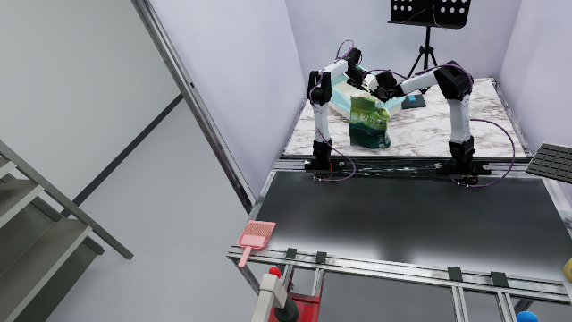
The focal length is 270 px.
If you measured straight from the pink utensil at x=254, y=233 to the spot at x=372, y=53 with a ruler, what would you get?
a) 0.9 m
b) 0.6 m
c) 1.3 m
d) 0.4 m
=> c
What's the distance from my viewpoint to the pink utensil at x=254, y=233?
a) 0.7 m
b) 2.1 m
c) 1.2 m
=> c
From where the camera stands, is the spot at x=220, y=27 or the dark grey base plate at x=420, y=99 closer?
a) the spot at x=220, y=27
b) the dark grey base plate at x=420, y=99
=> a
So how far away from us is the spot at x=378, y=65 in this picture?
a) 1.8 m
b) 3.1 m
=> a
Give me the range from the camera to the black tripod stand at x=430, y=16.
a) 2.3 m
b) 1.3 m
=> b
The spot at x=518, y=198 or the spot at x=372, y=53: which one is nearer the camera?
a) the spot at x=518, y=198
b) the spot at x=372, y=53
=> a
What depth does the camera see the spot at x=265, y=210 at?
a) 1.3 m
b) 0.9 m
c) 2.7 m
d) 1.9 m
=> a
